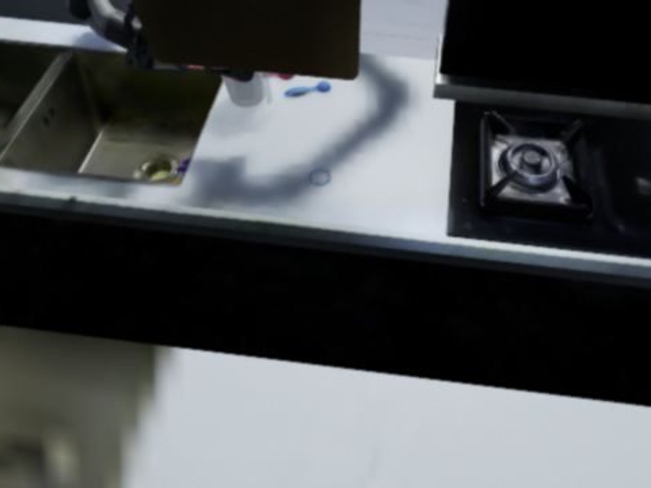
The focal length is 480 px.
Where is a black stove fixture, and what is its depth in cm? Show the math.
Location: (487, 198)
Endpoints: (480, 159), (589, 171)
Span in the image = sqrt((589 - 480)^2 + (171 - 159)^2) = 110 px
True span: about 22.1 cm
Distance = focal length * true span / span in the image = 480 * 22.1 / 110 = 96.4 cm
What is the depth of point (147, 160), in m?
1.292
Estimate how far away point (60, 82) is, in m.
1.169
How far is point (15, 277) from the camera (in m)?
1.677
